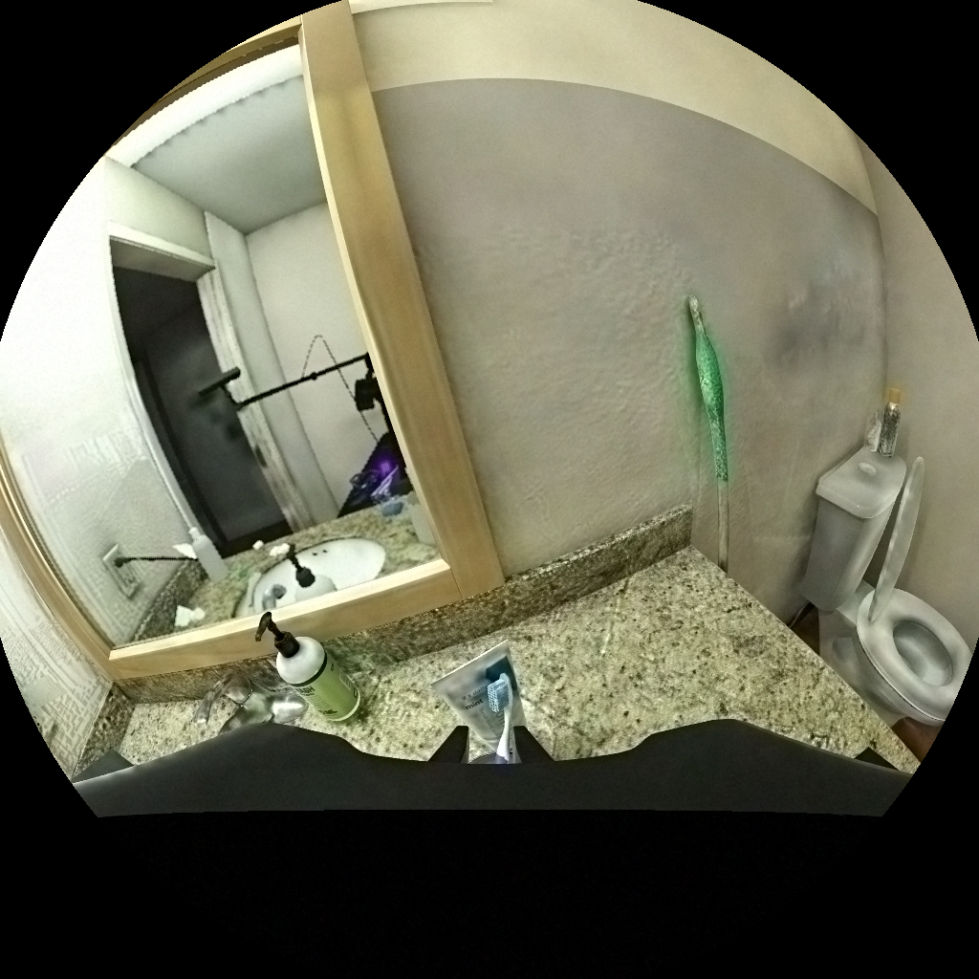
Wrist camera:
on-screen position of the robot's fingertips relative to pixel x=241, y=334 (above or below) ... Below.
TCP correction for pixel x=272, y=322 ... Left: 210 millimetres, up: 241 millimetres.
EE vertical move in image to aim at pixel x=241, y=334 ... Up.
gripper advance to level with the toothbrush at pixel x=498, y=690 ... 104 millimetres.
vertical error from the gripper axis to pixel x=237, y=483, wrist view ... Up: 84 millimetres.
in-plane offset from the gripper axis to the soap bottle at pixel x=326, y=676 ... Left: 196 millimetres, down: 147 millimetres.
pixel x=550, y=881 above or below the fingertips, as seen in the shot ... Below.
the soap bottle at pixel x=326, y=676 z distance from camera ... 350 millimetres.
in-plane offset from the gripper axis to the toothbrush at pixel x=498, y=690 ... Right: 6 millimetres, down: 52 millimetres.
